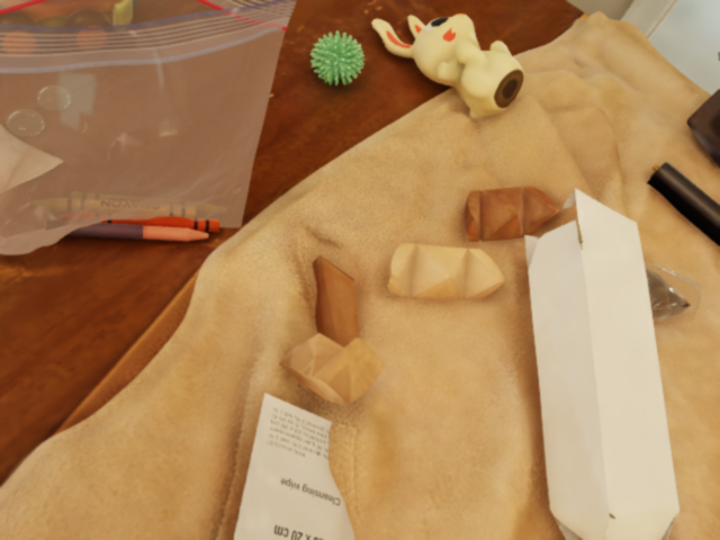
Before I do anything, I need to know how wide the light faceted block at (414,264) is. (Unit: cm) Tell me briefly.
I'd say 3.3 centimeters.
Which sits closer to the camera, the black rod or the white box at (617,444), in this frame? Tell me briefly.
The white box is closest.
